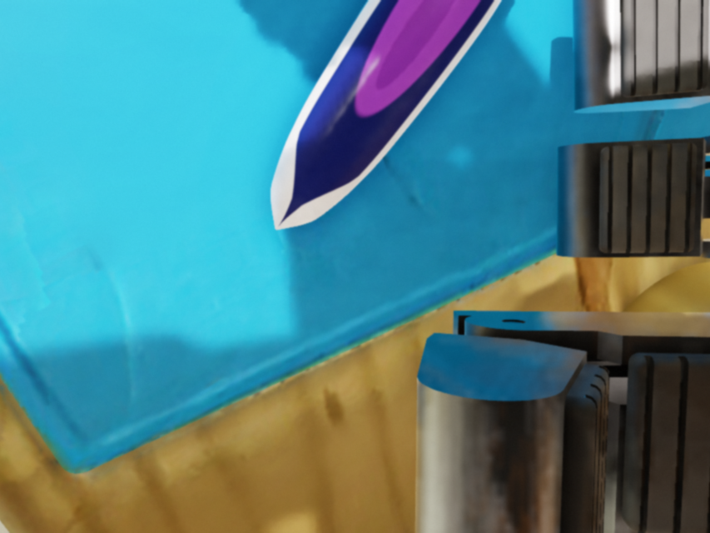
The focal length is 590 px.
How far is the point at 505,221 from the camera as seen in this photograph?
0.149m

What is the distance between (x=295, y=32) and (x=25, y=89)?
1.94 inches

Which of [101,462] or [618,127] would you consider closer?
[101,462]

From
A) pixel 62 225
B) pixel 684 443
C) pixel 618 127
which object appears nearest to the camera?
pixel 684 443

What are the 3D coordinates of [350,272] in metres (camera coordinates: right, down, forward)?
(-0.001, 0.001, 0.137)

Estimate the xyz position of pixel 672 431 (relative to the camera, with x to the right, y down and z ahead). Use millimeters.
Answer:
(36, 18, 67)

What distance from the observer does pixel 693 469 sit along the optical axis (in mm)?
68

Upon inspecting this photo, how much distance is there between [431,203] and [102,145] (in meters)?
0.072

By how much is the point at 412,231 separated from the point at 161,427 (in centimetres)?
7.3

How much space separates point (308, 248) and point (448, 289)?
1.58 inches

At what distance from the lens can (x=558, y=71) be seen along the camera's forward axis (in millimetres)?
139

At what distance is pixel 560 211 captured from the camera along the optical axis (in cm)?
12.4

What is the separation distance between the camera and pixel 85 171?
0.108 meters

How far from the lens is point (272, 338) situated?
0.445ft

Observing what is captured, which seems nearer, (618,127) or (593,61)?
(593,61)

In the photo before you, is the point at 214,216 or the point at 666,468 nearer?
the point at 666,468

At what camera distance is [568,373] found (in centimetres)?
5.6

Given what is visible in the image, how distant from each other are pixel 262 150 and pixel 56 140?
38mm

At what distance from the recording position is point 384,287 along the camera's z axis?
143 millimetres

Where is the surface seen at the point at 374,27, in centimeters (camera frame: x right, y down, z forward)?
(0.4, -4.3, 10.7)

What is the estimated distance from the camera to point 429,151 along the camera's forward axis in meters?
0.134

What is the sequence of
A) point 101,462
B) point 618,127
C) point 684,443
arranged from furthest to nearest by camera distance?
1. point 618,127
2. point 101,462
3. point 684,443
